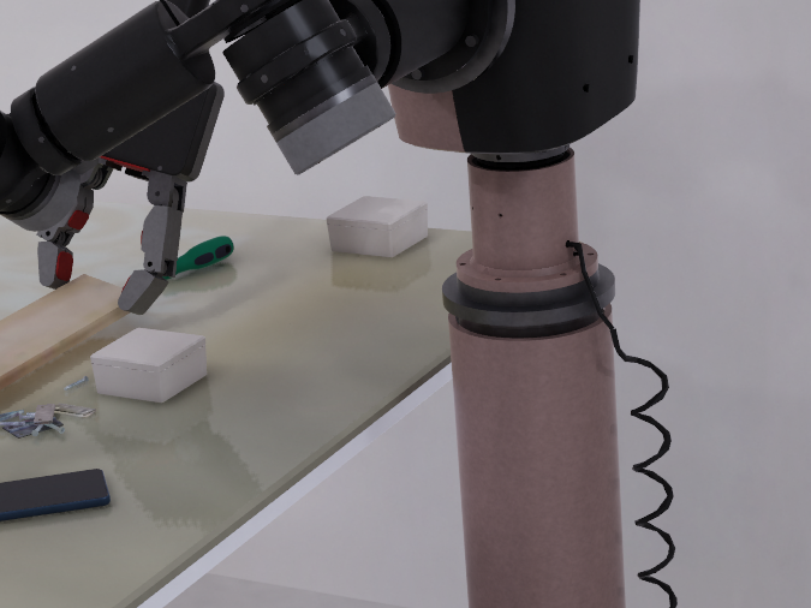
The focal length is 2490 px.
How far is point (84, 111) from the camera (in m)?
1.997
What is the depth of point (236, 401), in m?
2.499
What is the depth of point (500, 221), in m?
2.328
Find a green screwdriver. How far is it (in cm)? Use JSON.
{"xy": [213, 246], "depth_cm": 290.6}
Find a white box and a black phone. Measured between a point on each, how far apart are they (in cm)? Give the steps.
White box: at (121, 364), depth ~ 252.4 cm
Black phone: at (13, 493), depth ~ 231.0 cm
Difference in the image plane ~ 15.0 cm
Depth difference = 252.4 - 231.0 = 21.4 cm
Distance = sqrt(difference in the image plane**2 + depth difference**2) = sqrt(15.0**2 + 21.4**2) = 26.1 cm
